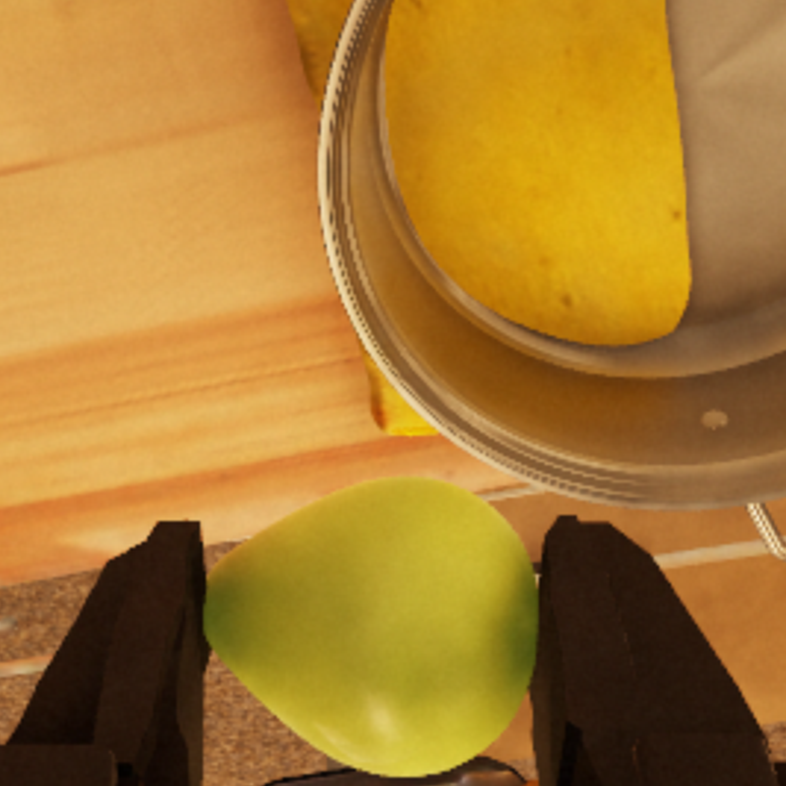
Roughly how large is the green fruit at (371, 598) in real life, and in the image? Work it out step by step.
Real span ≈ 3.4 cm
Edges: (288, 515), (503, 729)
Span in the image = √((503 - 288)² + (729 - 515)²) = 303 px
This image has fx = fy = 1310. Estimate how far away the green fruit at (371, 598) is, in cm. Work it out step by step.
Depth = focal length · real span / span in the image = 1310 · 3.4 / 303 = 14.7 cm
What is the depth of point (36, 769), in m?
0.118
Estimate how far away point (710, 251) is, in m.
0.196
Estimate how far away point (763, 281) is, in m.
0.199
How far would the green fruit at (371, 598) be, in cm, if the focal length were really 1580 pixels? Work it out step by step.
Depth = focal length · real span / span in the image = 1580 · 3.4 / 303 = 17.7 cm
